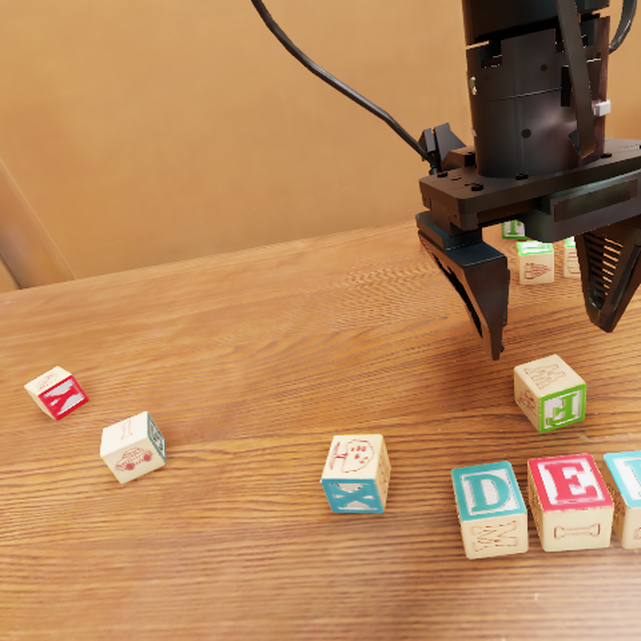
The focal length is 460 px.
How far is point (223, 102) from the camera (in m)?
0.57
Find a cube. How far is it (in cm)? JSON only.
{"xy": [548, 382], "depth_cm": 26.5}
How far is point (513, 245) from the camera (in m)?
0.49
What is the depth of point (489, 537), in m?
0.21
